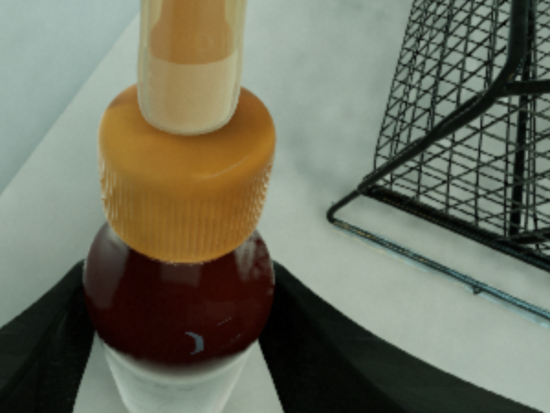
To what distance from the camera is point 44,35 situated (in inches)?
5.40

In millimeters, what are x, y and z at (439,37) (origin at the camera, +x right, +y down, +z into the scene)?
(113, -135, 303)

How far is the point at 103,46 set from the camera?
20.1 centimetres

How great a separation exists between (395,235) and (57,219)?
193 mm

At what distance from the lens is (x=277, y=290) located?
0.099 meters

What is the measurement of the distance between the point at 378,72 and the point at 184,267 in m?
0.251

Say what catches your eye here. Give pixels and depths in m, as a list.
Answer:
- red seasoning bottle (164, 360): 0.072 m

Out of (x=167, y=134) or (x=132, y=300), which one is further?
(x=132, y=300)

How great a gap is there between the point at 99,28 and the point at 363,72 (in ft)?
0.622

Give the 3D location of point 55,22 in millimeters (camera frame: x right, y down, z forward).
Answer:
(-115, -97, 141)

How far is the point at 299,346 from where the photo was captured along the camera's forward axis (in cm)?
9.0

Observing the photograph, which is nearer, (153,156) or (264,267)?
(153,156)

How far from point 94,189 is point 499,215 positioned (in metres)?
0.187

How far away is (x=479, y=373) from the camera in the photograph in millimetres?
220

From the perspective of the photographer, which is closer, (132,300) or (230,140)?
(230,140)

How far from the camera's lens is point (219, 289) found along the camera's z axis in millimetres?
73

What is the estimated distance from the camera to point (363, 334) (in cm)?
8.5

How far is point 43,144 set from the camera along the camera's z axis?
0.175 meters
